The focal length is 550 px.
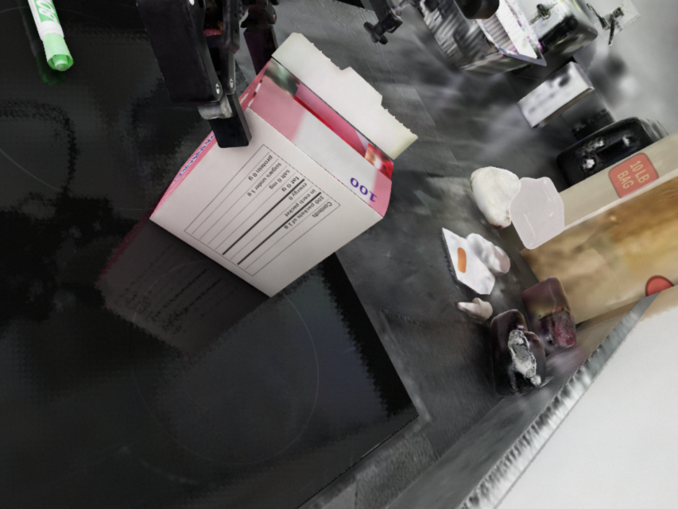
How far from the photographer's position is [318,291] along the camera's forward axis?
0.529 m

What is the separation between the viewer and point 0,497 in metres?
0.298

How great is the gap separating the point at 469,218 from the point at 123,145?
0.524 meters

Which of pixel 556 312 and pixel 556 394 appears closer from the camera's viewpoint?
pixel 556 394

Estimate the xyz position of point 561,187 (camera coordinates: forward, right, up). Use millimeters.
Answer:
(1170, 481, 145)

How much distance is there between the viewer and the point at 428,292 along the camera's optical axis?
0.661 m

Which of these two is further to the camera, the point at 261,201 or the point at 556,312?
the point at 556,312

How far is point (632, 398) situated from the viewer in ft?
1.619

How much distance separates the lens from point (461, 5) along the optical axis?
0.619m

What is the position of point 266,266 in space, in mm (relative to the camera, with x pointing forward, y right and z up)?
(455, -60, -10)

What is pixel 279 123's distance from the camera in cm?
35.9

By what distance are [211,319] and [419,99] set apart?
23.96 inches

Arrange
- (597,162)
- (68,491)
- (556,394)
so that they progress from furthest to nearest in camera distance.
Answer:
(597,162)
(556,394)
(68,491)

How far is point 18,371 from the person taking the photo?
33.2 cm

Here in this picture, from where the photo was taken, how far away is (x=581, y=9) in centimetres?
133.7

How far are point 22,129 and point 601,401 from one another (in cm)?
56.1

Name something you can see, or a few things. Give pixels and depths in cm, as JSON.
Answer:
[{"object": "pink white sweetener box", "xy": [316, 172], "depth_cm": 37.5}, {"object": "white packet", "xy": [480, 268], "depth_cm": 74.3}, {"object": "green white marker", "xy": [44, 21], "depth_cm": 44.7}]

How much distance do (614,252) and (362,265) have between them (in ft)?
1.429
